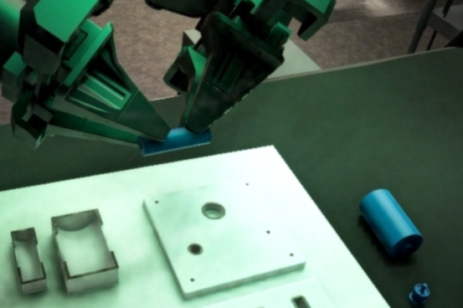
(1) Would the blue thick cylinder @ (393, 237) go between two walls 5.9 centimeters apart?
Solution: Yes
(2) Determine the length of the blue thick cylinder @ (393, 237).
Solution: 6.6 centimeters
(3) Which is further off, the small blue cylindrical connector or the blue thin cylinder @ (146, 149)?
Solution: The small blue cylindrical connector
